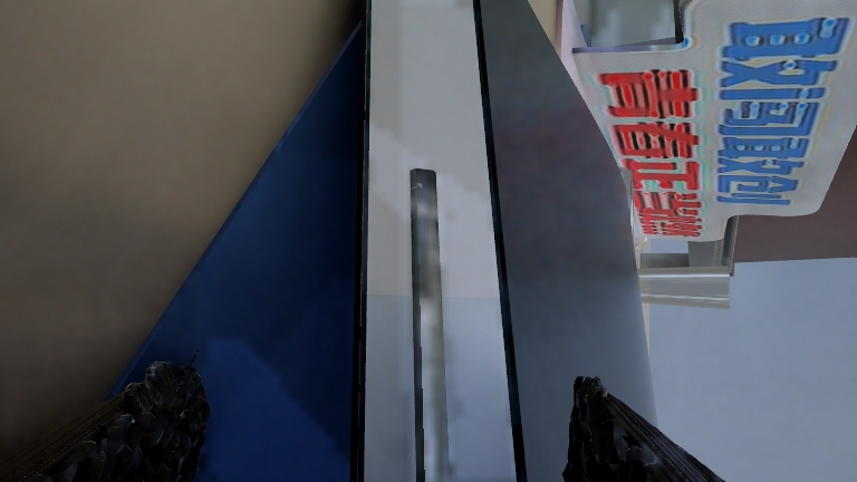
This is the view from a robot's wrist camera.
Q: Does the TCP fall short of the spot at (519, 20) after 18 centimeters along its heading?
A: no
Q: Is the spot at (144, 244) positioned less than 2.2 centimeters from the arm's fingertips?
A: no
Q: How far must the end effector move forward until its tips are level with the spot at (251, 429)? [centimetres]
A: 1.2 centimeters
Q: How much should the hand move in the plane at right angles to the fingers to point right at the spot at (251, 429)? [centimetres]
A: 3.0 centimeters left / 1.9 centimeters down
